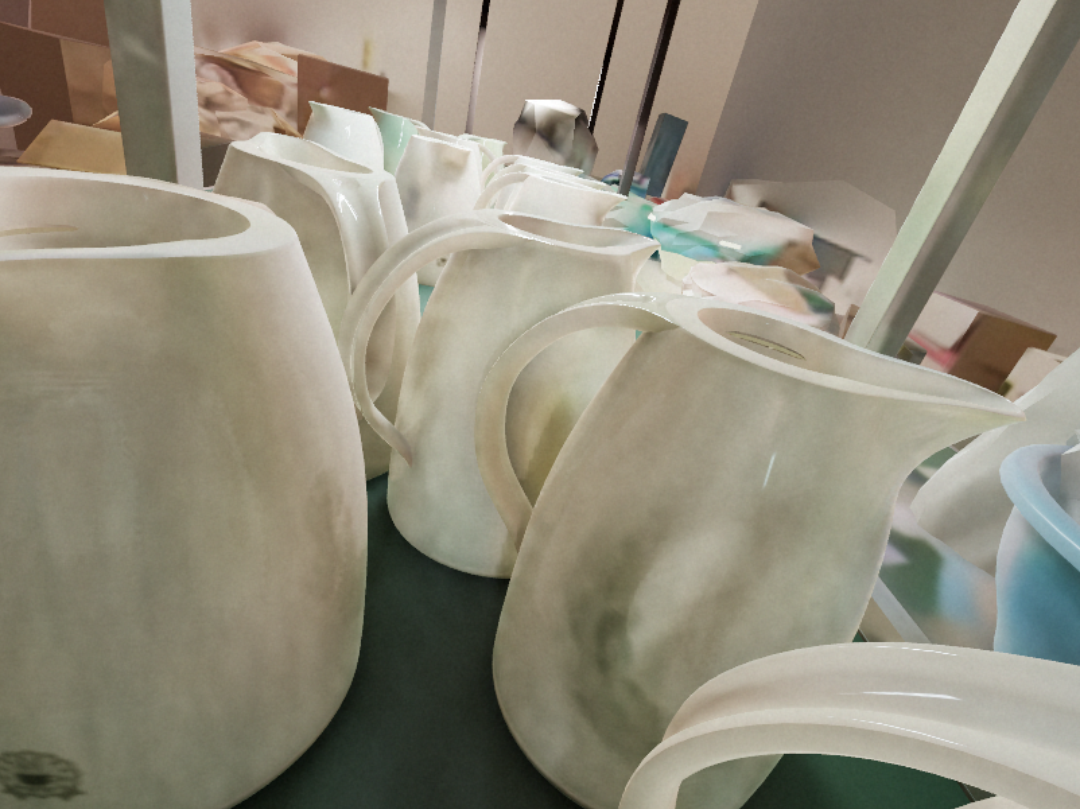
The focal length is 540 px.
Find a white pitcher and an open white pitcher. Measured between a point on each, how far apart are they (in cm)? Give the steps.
White pitcher: pixel (81, 467), depth ≈ 12.5 cm
Open white pitcher: pixel (700, 575), depth ≈ 17.2 cm
Difference in the image plane ≈ 16.2 cm
Depth difference = 17.2 − 12.5 = 4.7 cm
Distance = √(difference in the image plane² + depth difference²) = √(16.2² + 4.7²) = 16.9 cm
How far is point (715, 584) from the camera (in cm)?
17.1
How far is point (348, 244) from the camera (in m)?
0.271
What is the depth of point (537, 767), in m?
0.233
